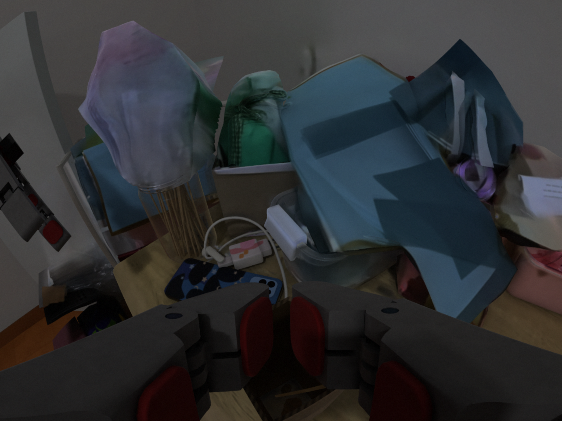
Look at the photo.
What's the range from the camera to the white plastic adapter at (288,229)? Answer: Roughly 11.4 inches
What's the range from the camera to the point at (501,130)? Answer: Roughly 12.5 inches
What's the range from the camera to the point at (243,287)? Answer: Roughly 4.7 inches
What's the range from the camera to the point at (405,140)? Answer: Roughly 15.6 inches
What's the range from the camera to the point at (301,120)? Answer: Roughly 18.1 inches
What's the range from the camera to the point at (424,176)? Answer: Roughly 14.6 inches
